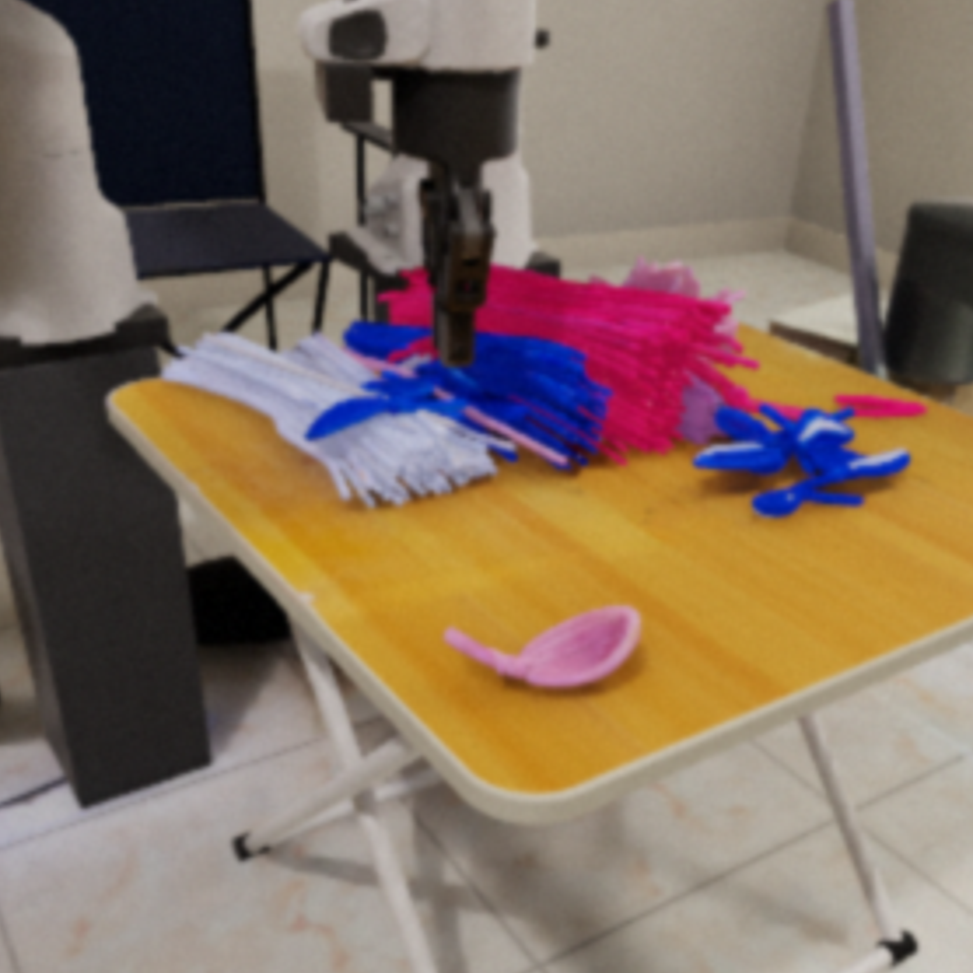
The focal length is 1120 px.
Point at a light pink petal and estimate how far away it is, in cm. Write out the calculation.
Pixel: (607, 645)
Endpoints: (476, 661), (640, 639)
Size in the image = sqrt((640 - 476)^2 + (661 - 639)^2) = 165 px
Physical size ≈ 8.2 cm
Distance from the camera = focal length * physical size / size in the image = 1120 * 8.2 / 165 = 55.7 cm
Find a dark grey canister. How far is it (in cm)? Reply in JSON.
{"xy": [960, 236], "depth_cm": 148.7}
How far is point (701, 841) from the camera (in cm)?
114.3
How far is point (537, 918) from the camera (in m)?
1.05
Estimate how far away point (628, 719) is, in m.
0.54
